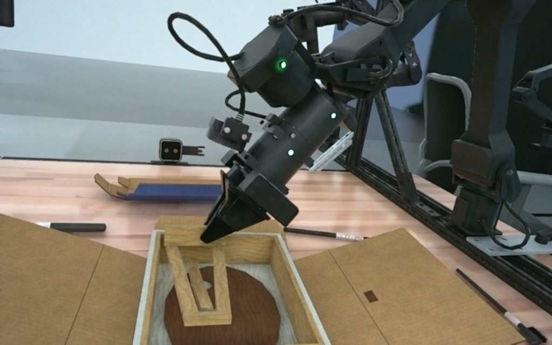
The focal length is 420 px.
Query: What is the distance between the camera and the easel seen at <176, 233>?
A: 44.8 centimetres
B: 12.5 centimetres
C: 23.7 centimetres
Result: A: 44.8 centimetres
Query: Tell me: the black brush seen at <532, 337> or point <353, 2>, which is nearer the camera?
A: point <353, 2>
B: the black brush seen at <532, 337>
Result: B: the black brush seen at <532, 337>
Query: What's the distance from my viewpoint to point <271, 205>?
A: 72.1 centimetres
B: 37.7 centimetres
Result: B: 37.7 centimetres
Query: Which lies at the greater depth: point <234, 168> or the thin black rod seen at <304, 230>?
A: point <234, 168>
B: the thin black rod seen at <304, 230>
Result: B: the thin black rod seen at <304, 230>
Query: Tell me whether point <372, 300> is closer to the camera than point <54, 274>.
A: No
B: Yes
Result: A: No
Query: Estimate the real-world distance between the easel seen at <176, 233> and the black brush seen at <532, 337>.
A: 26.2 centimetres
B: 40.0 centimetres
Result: B: 40.0 centimetres
